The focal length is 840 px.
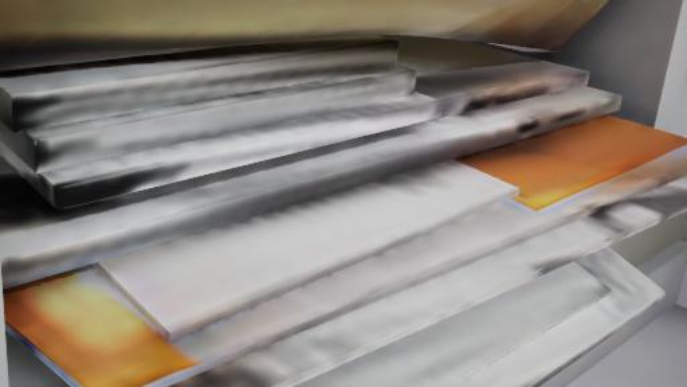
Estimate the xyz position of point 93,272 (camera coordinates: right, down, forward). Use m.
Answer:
(-0.046, 0.014, 0.154)

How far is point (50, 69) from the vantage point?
16.3 centimetres

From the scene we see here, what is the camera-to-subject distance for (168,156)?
0.535ft

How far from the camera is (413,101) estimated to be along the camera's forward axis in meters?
0.216

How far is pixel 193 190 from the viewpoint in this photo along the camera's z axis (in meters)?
0.174

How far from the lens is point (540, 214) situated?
0.199m

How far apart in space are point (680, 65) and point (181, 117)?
195mm

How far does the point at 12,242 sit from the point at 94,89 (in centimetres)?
3.2

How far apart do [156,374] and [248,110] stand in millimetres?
71

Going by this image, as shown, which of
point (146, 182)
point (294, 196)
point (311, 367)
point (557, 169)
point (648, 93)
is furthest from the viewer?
point (648, 93)

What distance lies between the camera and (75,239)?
148mm

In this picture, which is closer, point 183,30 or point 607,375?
point 183,30

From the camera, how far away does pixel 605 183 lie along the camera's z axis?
223 millimetres

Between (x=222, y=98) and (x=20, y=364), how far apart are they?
0.223 feet

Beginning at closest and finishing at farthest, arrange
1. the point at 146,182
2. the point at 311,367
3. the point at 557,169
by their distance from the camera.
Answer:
the point at 311,367 → the point at 146,182 → the point at 557,169

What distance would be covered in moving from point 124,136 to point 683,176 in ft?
0.522

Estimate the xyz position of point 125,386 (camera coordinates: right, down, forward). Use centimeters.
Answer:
(-3.2, 2.8, 12.3)

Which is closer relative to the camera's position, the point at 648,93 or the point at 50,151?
the point at 50,151

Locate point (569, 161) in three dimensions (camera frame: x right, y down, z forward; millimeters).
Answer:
(63, -9, 236)

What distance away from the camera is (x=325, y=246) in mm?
167

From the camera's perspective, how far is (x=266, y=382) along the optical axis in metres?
0.132

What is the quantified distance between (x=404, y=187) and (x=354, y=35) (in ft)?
0.134

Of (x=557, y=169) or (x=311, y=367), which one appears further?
(x=557, y=169)
